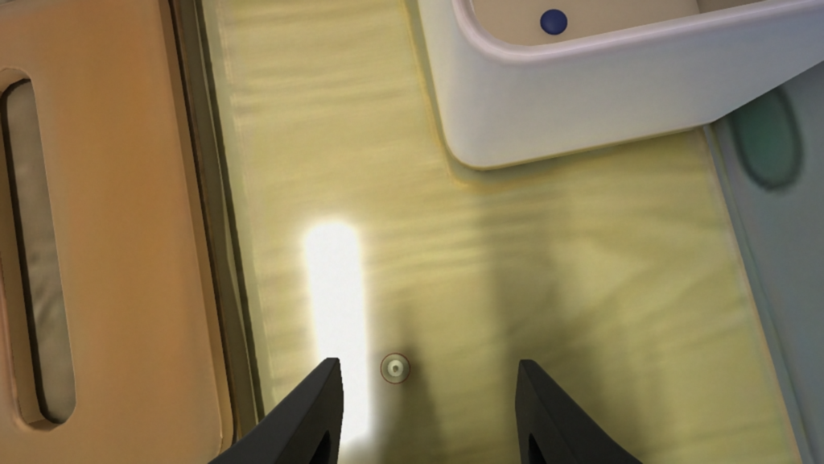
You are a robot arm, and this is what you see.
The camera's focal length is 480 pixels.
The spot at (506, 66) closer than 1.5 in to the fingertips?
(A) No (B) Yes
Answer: (A)
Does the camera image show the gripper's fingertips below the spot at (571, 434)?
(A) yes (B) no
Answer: (B)
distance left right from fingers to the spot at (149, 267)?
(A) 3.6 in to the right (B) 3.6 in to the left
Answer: (B)
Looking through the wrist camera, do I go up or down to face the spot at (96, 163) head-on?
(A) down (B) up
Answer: (B)
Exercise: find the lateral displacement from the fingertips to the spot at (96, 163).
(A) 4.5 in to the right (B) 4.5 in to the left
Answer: (B)
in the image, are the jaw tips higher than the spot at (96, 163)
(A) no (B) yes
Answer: (A)
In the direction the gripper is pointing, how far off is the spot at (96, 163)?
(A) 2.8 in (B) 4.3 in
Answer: (A)
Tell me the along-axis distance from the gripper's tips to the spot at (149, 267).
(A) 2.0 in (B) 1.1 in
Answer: (A)
